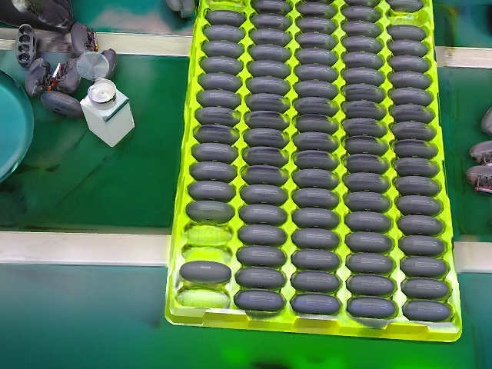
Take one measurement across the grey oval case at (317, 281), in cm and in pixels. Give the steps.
Physical size ≈ 6.9 cm
Edge pixels: (289, 280), (340, 283)
Size in pixels = √((340 - 289)² + (283 - 280)²) = 51 px
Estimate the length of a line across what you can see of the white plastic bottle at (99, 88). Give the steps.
Physical size ≈ 13.7 cm
Edge pixels: (87, 52), (118, 141)
Size in pixels = √((118 - 87)² + (141 - 52)²) = 94 px
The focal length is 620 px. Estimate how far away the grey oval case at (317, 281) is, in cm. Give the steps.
Depth = focal length × physical size / size in pixels = 620 × 6.9 / 51 = 83.9 cm
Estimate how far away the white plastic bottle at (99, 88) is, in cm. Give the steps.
Depth = focal length × physical size / size in pixels = 620 × 13.7 / 94 = 90.4 cm
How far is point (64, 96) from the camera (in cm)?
92.9
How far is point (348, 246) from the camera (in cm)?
86.8
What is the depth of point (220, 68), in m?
0.965
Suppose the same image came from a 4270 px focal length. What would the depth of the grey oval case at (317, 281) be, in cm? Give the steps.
Depth = focal length × physical size / size in pixels = 4270 × 6.9 / 51 = 577.7 cm
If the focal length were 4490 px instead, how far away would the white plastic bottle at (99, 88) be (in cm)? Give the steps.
Depth = focal length × physical size / size in pixels = 4490 × 13.7 / 94 = 654.4 cm
